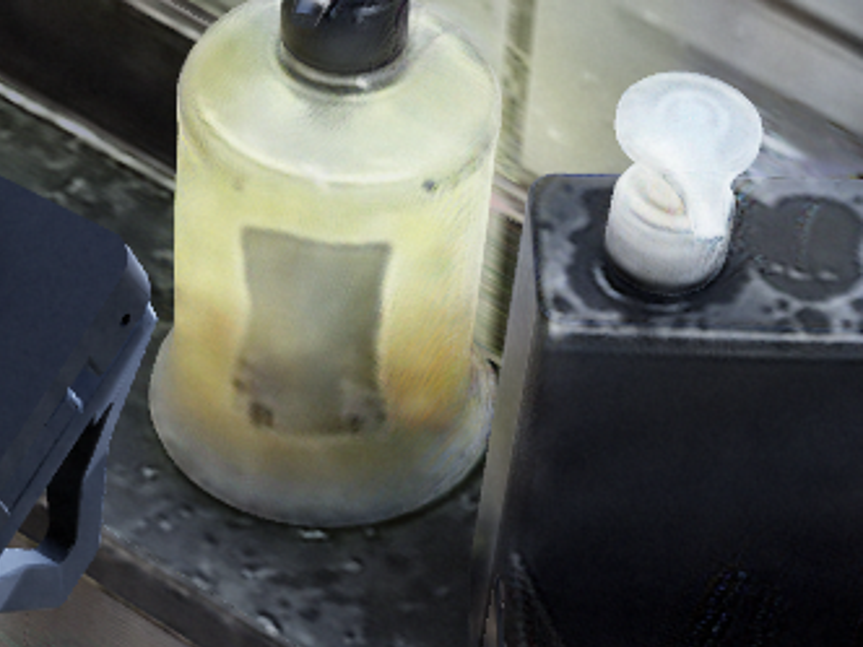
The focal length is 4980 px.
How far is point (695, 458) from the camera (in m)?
1.136
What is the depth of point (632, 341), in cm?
111.0
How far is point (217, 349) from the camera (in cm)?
122.1
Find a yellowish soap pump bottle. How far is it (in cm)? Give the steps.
Position in the image: (274, 305)
Edge pixels: (174, 257), (480, 267)
Span in pixels = √((480 − 174)² + (267 − 257)²) = 306 px
Physical span ≈ 7.5 cm
Distance = focal length × physical span / span in pixels = 4980 × 7.5 / 306 = 122.1 cm
